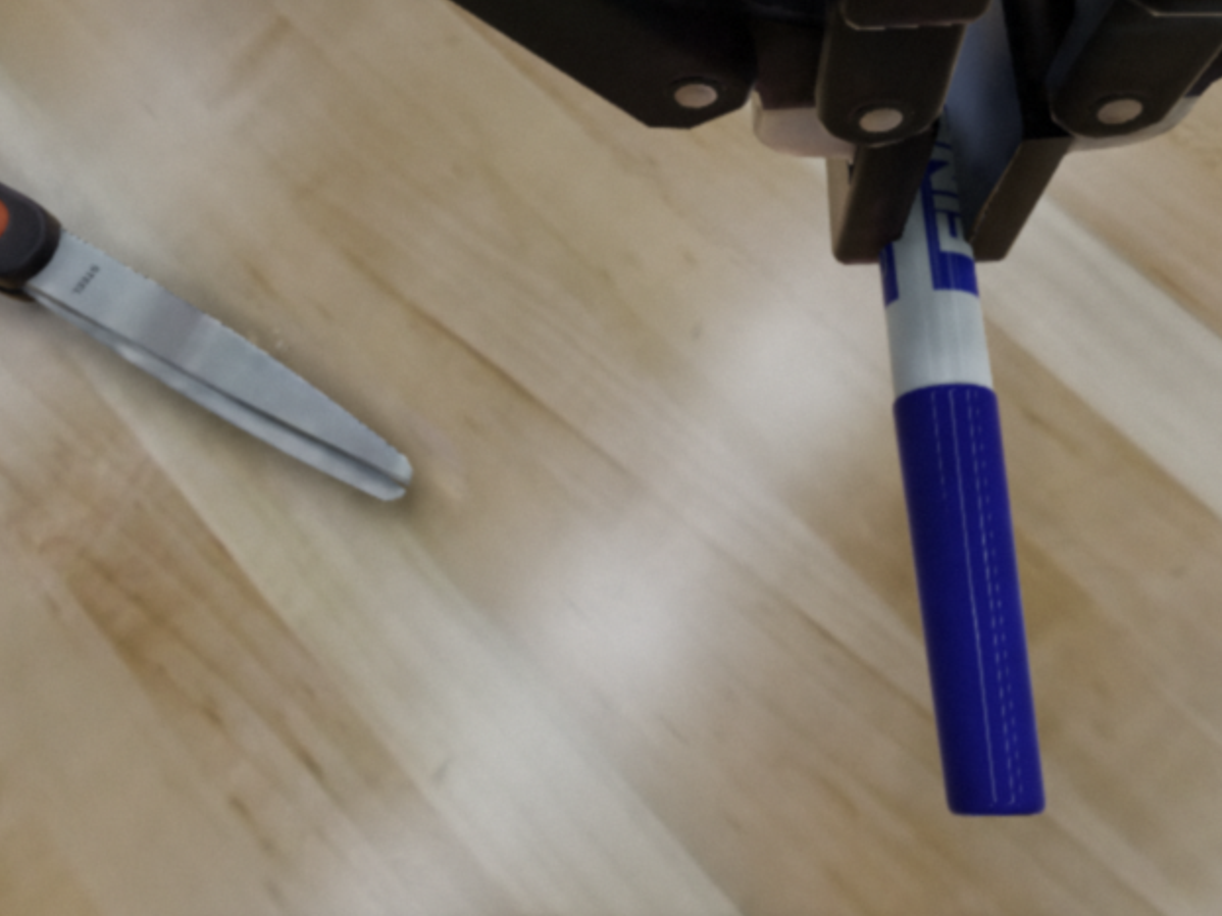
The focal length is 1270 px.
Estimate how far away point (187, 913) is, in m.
0.213
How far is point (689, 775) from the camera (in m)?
0.213
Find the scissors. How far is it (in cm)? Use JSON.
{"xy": [218, 363], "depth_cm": 23.8}
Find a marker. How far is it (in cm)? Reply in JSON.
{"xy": [926, 267], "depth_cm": 15.3}
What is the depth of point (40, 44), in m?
0.279
